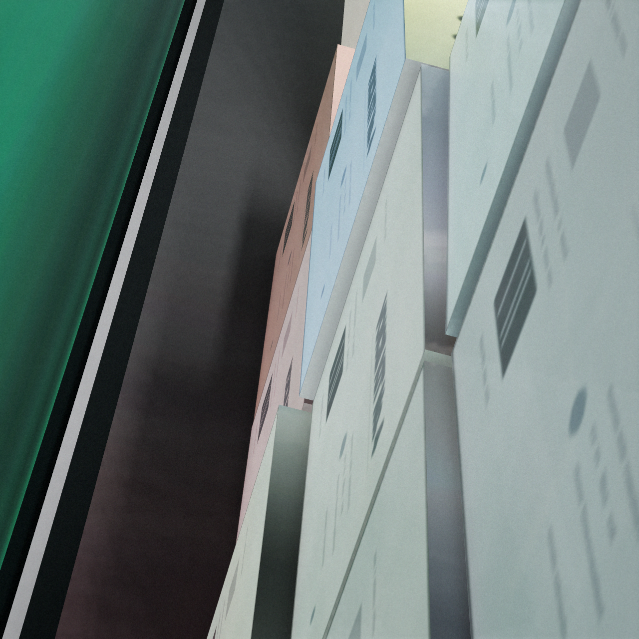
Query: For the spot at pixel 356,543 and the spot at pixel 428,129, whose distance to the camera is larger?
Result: The spot at pixel 428,129, it's more distant.
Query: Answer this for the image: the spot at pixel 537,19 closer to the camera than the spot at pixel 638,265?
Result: No.
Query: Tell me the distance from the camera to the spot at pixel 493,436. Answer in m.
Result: The depth is 0.263m.
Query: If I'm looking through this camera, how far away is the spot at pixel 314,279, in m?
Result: Somewhere near 0.537m.
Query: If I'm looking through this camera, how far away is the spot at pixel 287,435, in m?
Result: Roughly 0.483m.
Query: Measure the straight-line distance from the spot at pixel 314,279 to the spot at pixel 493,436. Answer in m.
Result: My estimate is 0.277m.
